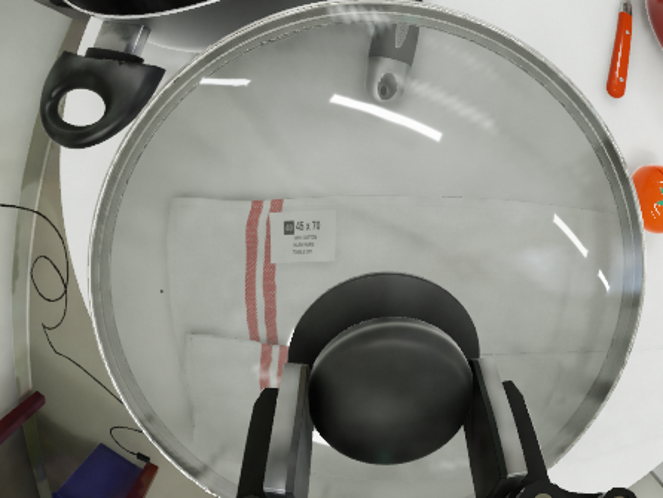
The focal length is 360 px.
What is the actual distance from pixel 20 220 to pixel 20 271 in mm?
215

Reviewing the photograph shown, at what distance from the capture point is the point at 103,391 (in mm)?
1201

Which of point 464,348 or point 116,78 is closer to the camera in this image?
point 464,348

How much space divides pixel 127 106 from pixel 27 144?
1.23m

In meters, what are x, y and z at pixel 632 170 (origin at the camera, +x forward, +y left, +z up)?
(0.233, -0.258, 0.072)

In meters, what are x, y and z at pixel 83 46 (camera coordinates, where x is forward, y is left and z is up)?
(0.242, 0.227, 0.183)

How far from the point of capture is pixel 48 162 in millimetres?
1015

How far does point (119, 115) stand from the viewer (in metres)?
0.15

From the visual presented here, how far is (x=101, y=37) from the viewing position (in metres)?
0.15

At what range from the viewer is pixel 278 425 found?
0.07 meters

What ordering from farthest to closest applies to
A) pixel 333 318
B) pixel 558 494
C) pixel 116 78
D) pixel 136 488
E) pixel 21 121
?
1. pixel 136 488
2. pixel 21 121
3. pixel 116 78
4. pixel 333 318
5. pixel 558 494

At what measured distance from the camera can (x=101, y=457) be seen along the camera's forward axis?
120.8cm

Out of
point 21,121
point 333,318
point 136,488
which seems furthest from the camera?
point 136,488

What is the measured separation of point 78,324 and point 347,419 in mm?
1460

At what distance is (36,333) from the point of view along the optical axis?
1.18m

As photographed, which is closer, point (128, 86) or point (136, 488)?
point (128, 86)

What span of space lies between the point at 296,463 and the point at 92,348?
1460 mm

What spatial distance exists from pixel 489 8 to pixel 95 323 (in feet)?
1.05

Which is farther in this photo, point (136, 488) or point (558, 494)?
point (136, 488)

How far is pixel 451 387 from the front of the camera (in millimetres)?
82

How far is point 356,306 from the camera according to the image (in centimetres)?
10.1

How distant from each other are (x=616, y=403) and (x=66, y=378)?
1.77 metres

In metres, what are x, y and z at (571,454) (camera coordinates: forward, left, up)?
(0.289, -0.258, -0.223)
